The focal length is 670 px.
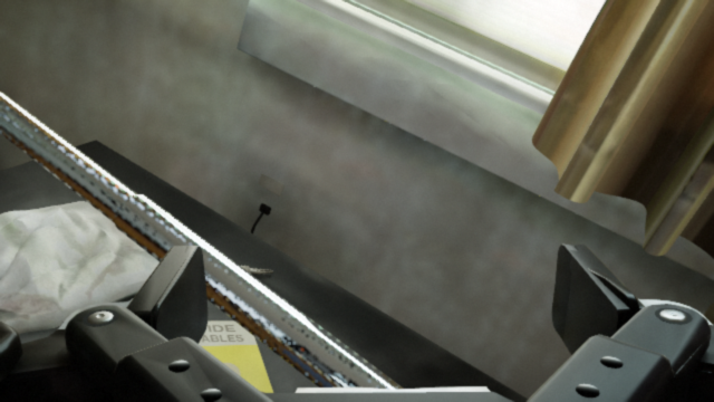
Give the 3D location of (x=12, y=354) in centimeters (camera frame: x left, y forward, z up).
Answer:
(5.7, 11.0, -2.5)

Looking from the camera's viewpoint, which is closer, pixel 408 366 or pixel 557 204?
pixel 408 366

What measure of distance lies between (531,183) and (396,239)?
11.49 inches

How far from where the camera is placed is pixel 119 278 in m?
0.838

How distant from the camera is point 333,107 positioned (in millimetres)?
1263

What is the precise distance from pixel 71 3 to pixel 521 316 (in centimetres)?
110.7

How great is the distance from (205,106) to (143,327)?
50.81 inches

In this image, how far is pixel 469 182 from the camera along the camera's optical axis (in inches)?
48.25

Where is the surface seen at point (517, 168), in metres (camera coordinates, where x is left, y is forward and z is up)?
(-0.282, 1.173, 0.058)

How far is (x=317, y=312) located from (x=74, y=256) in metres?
0.337

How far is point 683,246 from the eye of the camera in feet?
3.672

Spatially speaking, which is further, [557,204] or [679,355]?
[557,204]

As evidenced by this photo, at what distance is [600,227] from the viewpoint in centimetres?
117.4

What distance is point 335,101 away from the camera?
4.122 feet

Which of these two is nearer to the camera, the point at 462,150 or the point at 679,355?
the point at 679,355

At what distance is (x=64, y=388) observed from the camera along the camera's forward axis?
113 millimetres

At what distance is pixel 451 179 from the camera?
4.052ft
